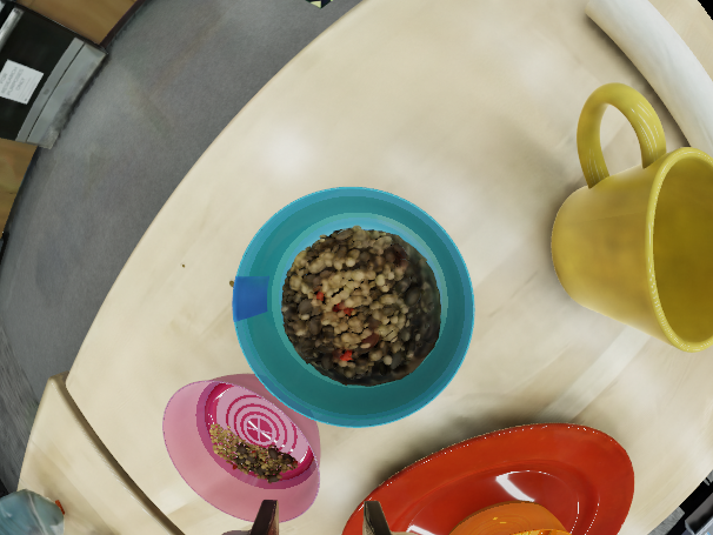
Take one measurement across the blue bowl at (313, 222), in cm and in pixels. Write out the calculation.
Physical size ≈ 12.2 cm
Edge pixels: (232, 307), (475, 307)
Size in the image = 475 - 232 = 243 px
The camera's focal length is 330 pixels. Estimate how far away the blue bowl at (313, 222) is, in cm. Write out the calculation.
Distance from the camera = focal length · physical size / size in the image = 330 · 12.2 / 243 = 16.6 cm
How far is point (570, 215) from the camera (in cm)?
14.4
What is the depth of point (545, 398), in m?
0.181
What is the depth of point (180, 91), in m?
1.279
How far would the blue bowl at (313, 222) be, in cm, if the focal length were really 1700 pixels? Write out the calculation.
Distance from the camera = focal length · physical size / size in the image = 1700 · 12.2 / 243 = 85.3 cm
